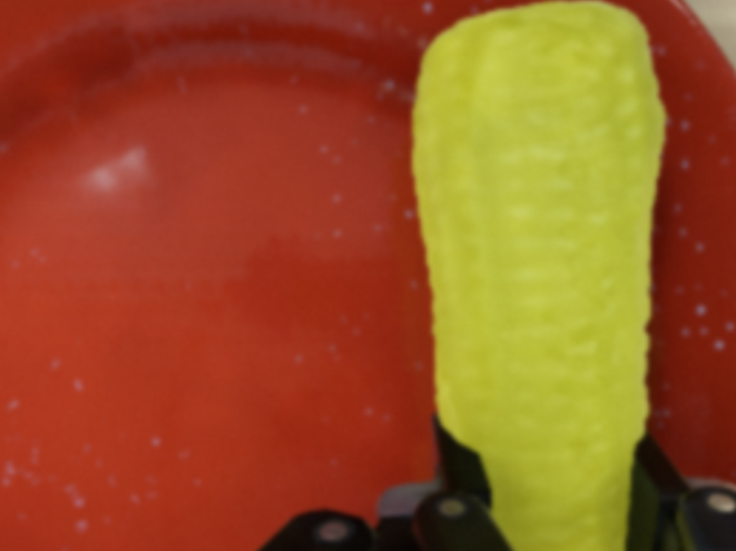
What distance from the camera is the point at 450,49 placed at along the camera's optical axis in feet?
0.493

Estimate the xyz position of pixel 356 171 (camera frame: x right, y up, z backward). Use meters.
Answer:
(-0.002, 0.023, -0.199)

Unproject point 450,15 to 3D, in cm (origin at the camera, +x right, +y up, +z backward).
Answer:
(1.8, 5.3, -18.5)

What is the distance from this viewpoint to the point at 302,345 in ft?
0.651

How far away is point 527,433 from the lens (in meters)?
0.139

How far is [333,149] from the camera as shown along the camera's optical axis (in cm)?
19.9

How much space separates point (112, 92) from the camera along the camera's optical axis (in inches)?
7.78

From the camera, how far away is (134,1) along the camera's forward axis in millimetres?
186

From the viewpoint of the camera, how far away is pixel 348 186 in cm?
19.9

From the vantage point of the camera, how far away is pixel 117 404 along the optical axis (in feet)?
0.650
